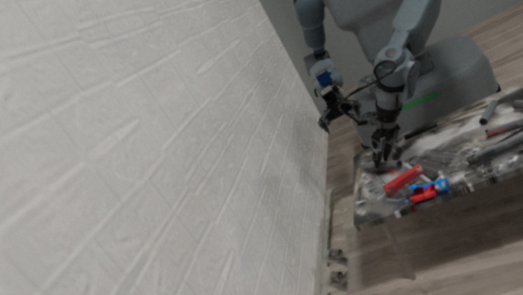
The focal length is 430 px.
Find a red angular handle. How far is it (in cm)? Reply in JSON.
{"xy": [411, 172], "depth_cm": 109.7}
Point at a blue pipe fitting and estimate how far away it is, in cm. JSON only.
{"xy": [416, 197], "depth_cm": 98.8}
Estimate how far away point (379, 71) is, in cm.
101.0
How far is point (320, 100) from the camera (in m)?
2.775
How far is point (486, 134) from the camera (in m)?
1.071
